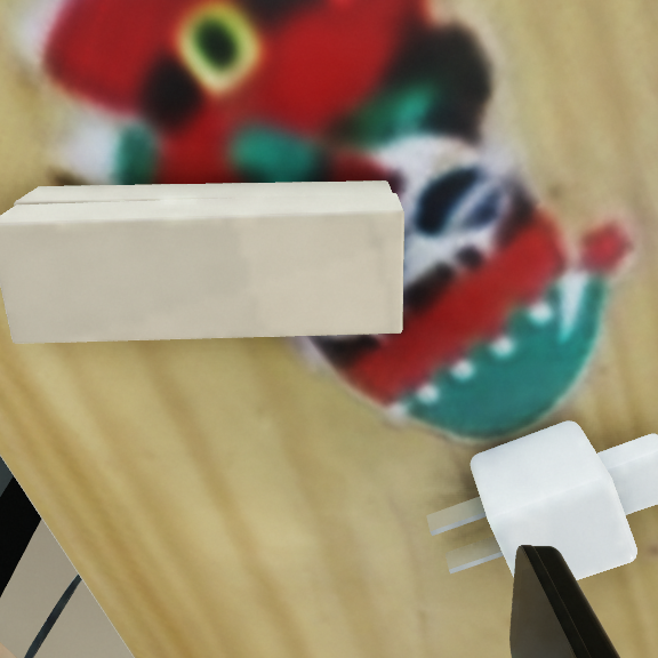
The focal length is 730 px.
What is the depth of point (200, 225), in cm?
13.1
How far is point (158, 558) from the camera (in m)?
0.198
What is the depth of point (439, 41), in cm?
14.6
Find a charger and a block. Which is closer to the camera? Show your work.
Charger: at (554, 472), depth ≈ 16.3 cm
Block: at (109, 246), depth ≈ 13.3 cm
Compare the depths: 13.3 < 16.3
Closer to the camera: block
